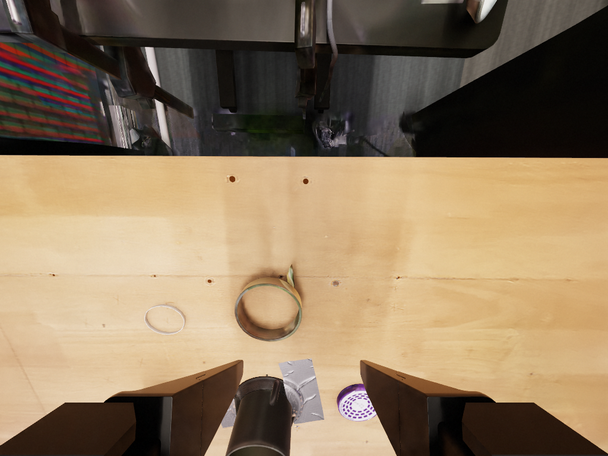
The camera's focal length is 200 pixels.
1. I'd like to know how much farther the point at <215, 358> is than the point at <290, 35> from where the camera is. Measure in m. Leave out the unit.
0.085
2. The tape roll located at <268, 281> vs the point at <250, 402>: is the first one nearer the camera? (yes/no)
Yes
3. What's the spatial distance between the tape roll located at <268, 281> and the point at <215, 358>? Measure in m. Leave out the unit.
0.160
